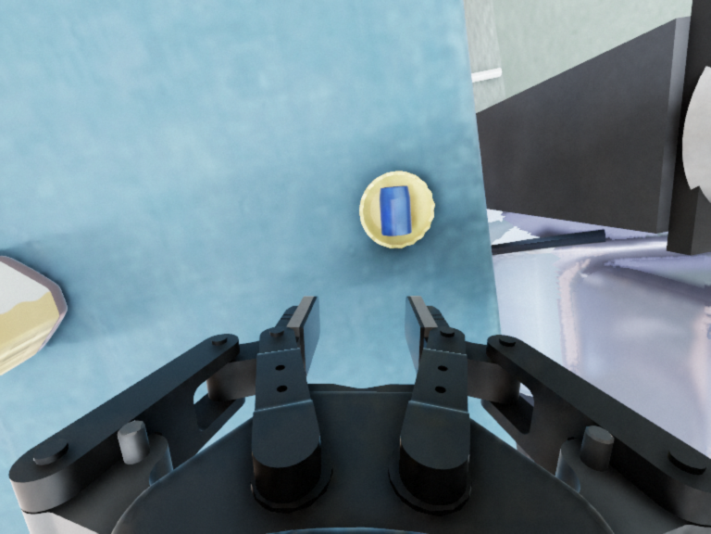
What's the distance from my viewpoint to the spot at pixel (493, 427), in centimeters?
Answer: Approx. 26.6 cm.
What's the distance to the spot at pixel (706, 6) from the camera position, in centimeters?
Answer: Approx. 19.2 cm.
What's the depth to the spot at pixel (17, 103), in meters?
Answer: Approx. 0.177 m.
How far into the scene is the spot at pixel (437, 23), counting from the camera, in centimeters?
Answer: Approx. 18.7 cm.
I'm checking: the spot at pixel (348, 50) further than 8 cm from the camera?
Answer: Yes.
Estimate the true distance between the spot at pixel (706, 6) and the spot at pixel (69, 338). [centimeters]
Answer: Approx. 45.8 cm.
